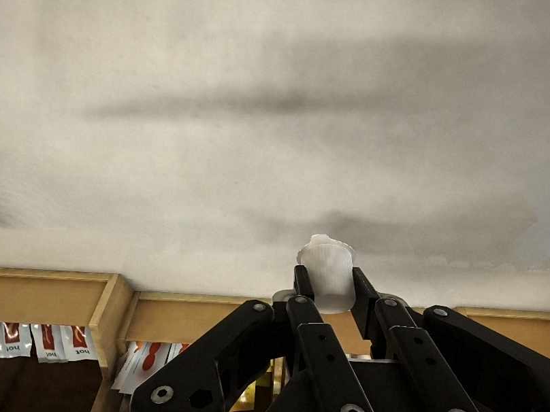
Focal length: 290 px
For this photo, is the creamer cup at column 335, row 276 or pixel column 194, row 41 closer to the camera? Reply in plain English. Pixel column 194, row 41 is closer to the camera.
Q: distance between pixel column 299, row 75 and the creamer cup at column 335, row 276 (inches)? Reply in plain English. About 3.9 inches apart.
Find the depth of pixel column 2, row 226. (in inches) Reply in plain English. Estimated at 9.0 inches.
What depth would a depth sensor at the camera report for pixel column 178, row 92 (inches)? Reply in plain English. 5.3 inches.
